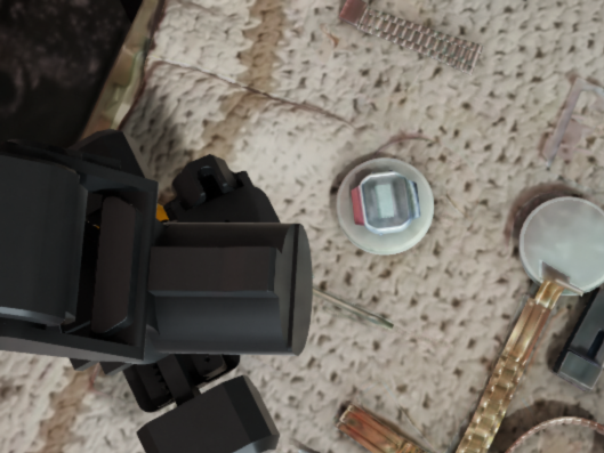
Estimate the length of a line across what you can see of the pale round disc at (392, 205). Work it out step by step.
Physical size ≈ 5.6 cm
Edge pixels: (335, 205), (433, 205)
Size in pixels = 433 - 335 = 98 px
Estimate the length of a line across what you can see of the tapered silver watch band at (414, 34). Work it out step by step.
Physical size ≈ 8.7 cm
Edge pixels: (343, 6), (477, 60)
Size in pixels = √((477 - 343)² + (60 - 6)²) = 144 px
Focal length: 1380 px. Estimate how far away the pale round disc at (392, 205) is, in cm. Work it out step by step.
Depth = focal length × physical size / size in pixels = 1380 × 5.6 / 98 = 78.9 cm
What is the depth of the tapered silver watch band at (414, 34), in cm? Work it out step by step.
Depth = focal length × physical size / size in pixels = 1380 × 8.7 / 144 = 83.4 cm
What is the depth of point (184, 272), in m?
0.564
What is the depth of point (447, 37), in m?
0.824
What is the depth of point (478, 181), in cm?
80.7
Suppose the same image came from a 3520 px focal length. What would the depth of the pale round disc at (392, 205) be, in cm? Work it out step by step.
Depth = focal length × physical size / size in pixels = 3520 × 5.6 / 98 = 201.1 cm
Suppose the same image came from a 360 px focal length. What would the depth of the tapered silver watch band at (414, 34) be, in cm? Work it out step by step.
Depth = focal length × physical size / size in pixels = 360 × 8.7 / 144 = 21.7 cm
